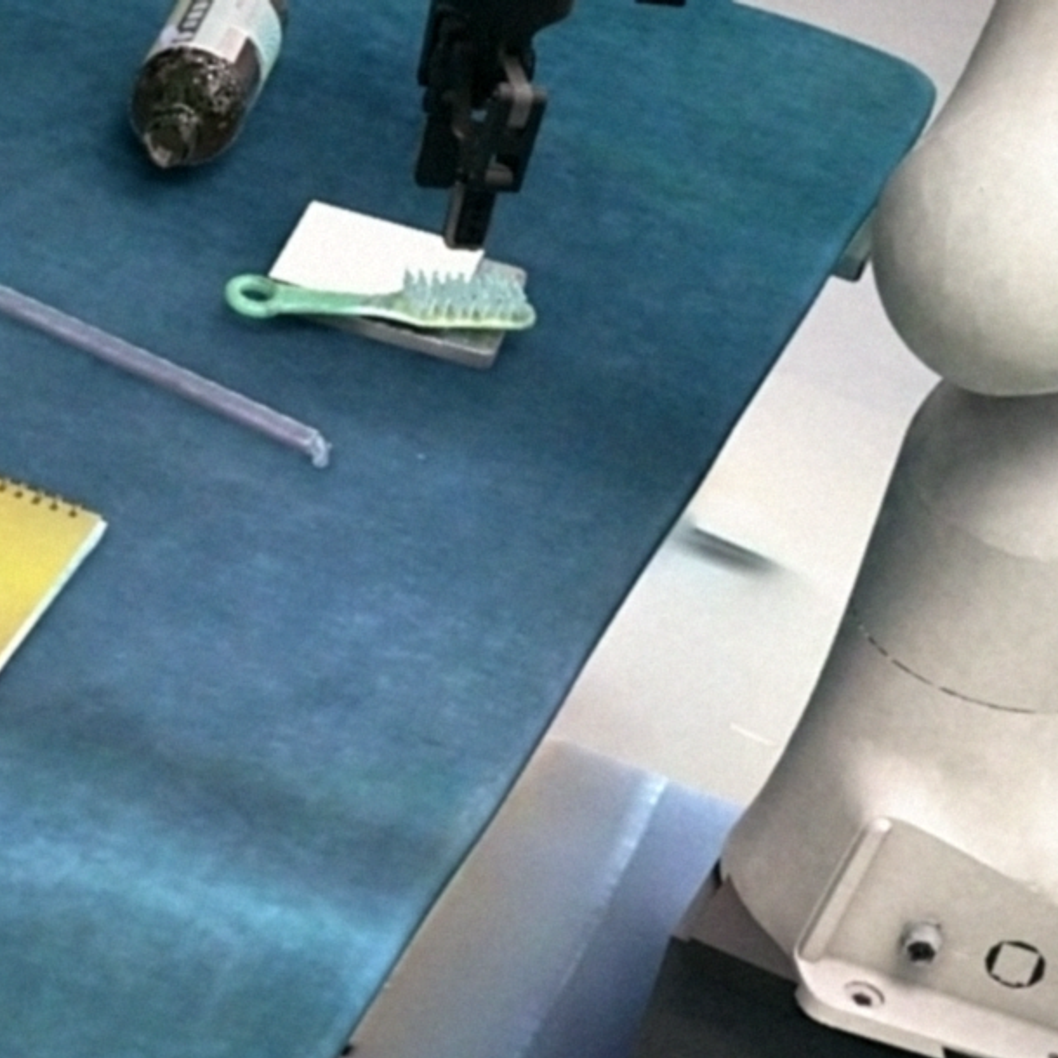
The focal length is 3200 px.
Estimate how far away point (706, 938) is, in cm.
129.3
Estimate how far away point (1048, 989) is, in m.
1.26
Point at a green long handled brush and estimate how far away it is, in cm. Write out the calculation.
Pixel: (426, 308)
Endpoints: (225, 284), (526, 302)
Apparent size = sqrt((526 - 225)^2 + (302 - 284)^2) = 302 px
Physical size ≈ 16.0 cm
Depth = focal length * physical size / apparent size = 3200 * 16.0 / 302 = 169.5 cm
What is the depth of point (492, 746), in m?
1.40
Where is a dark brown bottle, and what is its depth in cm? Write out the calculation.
Pixel: (178, 96)
Endpoints: (151, 48), (255, 98)
Apparent size = sqrt((255 - 151)^2 + (98 - 48)^2) = 115 px
Physical size ≈ 6.5 cm
Depth = focal length * physical size / apparent size = 3200 * 6.5 / 115 = 180.9 cm
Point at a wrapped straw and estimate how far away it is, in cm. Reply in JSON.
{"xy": [82, 330], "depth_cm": 161.3}
